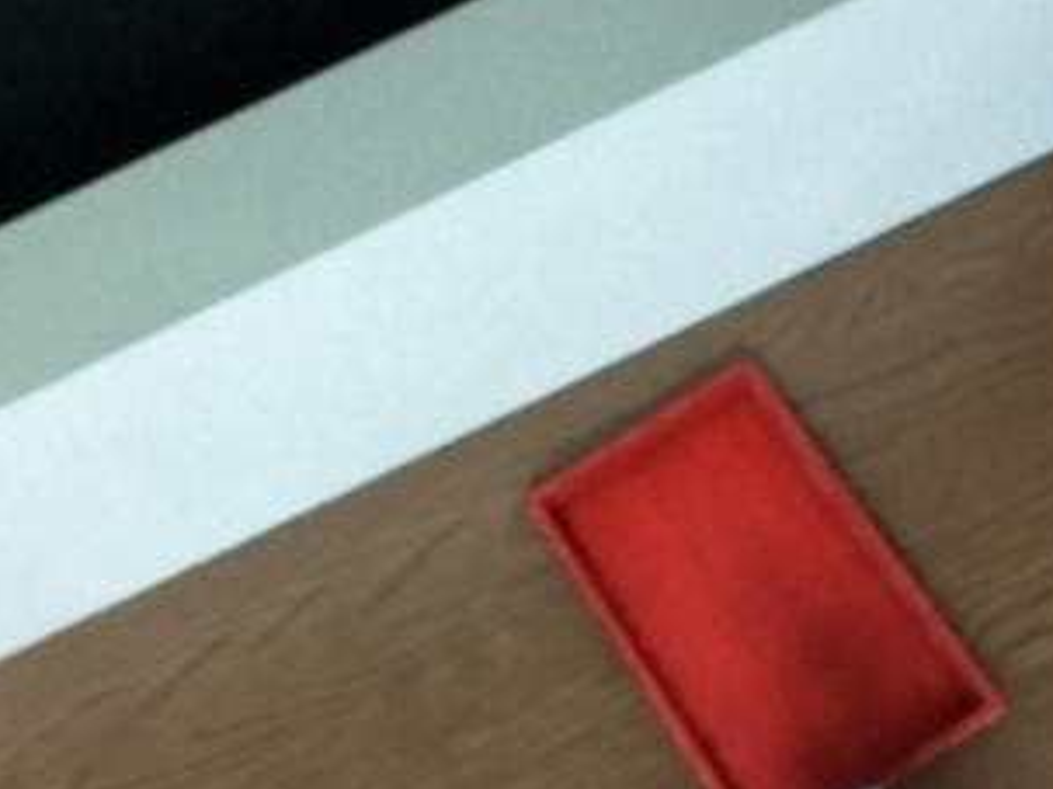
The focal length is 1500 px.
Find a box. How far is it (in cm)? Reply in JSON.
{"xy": [766, 658], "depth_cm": 111.0}
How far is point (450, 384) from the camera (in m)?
1.120
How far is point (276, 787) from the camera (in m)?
1.140
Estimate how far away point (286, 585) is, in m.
1.197
